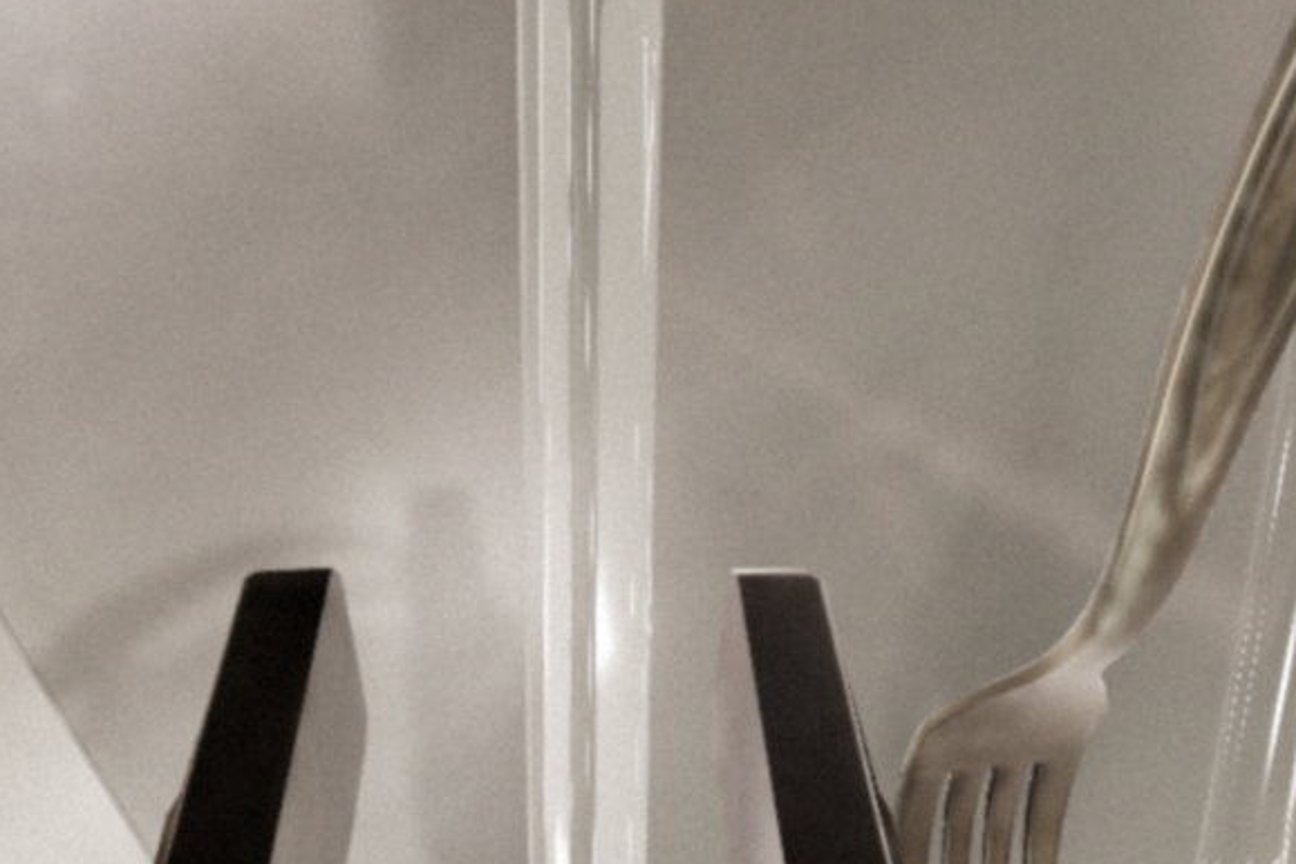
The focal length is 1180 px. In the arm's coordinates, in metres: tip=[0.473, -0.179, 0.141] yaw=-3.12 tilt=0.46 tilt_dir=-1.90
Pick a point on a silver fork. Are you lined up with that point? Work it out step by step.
Silver fork: at (1048, 710)
Where the gripper would land: (479, 470)
Gap right in the picture ≈ 0.069 m
Gap up in the picture ≈ -0.031 m
Picture right, in the arm's axes = (cos(yaw), sin(yaw)) = (cos(-3.12), sin(-3.12)) = (-1.000, -0.022)
Picture up, in the arm's axes = (-sin(yaw), cos(yaw)) = (0.022, -1.000)
Move = gap right × picture right + gap up × picture up = 0.069 × (-1.000, -0.022) + (-0.031) × (0.022, -1.000) = (-0.070, 0.029) m
New position = tip + move = (0.473, -0.179) + (-0.070, 0.029) = (0.403, -0.150) m
Length of the move = √((-0.070)² + 0.029²) = 0.076 m
Lined up (within 0.02 m)? 0.076 ≥ 0.02, so no
